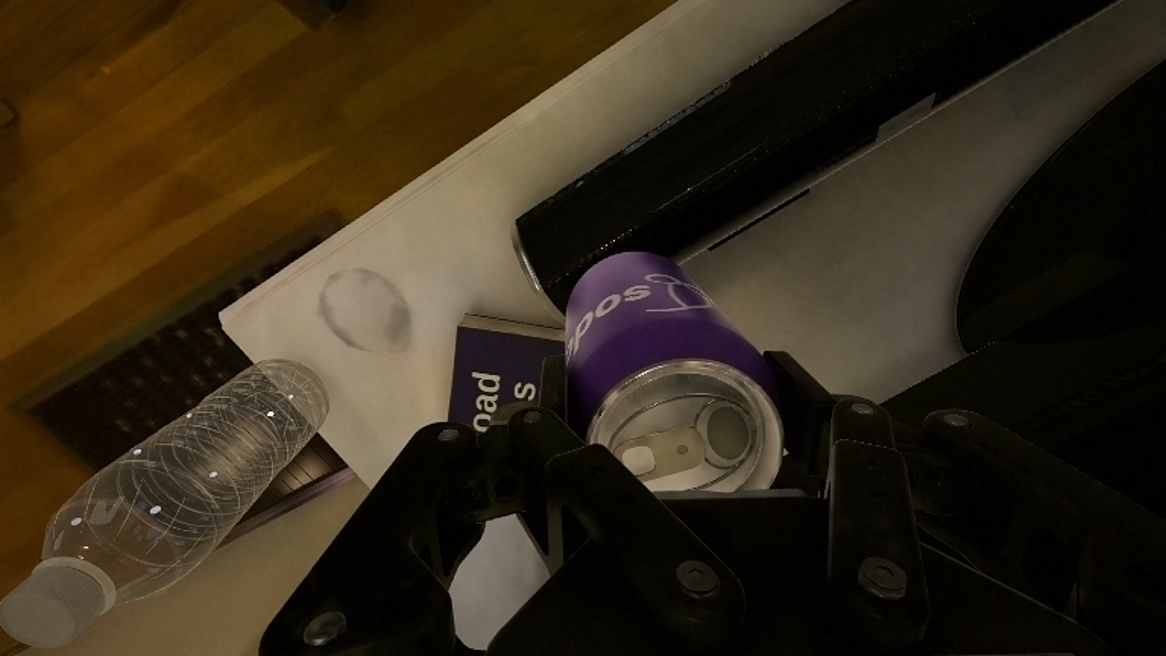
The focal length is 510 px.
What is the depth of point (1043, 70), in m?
0.315
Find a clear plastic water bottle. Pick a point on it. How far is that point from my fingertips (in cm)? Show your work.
Where the fingertips would meet: pixel (661, 375), depth ≈ 17.0 cm
Clear plastic water bottle: pixel (138, 500), depth ≈ 22.4 cm
Forward = object depth - fingertip depth = 22.4 - 17.0 = 5.4 cm
Right of the fingertips ≈ -22.1 cm
Down from the fingertips ≈ 6.0 cm
Total distance = √(forward² + right² + down²) = √(5.4² + (-22.1)² + 6.0²) = 23.5 cm
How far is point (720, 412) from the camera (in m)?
0.136
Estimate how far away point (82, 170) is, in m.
0.942
